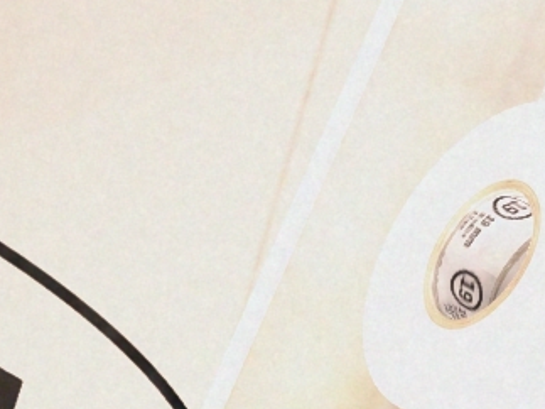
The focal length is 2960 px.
Tell me the distance between the camera and the spot at pixel [474, 117]. In m, please.
~0.774 m.
Tell me the distance between the camera and the white tape at [481, 369]. In m, please.
~0.636 m.
Tell me the distance between the camera and the spot at pixel [382, 332]. In m, please.
~0.673 m.
Tell me the distance between the camera and the spot at pixel [328, 142]. In m, please.
~0.762 m.
Tell me the distance between the camera and the spot at pixel [458, 110]. In m, please.
~0.772 m.
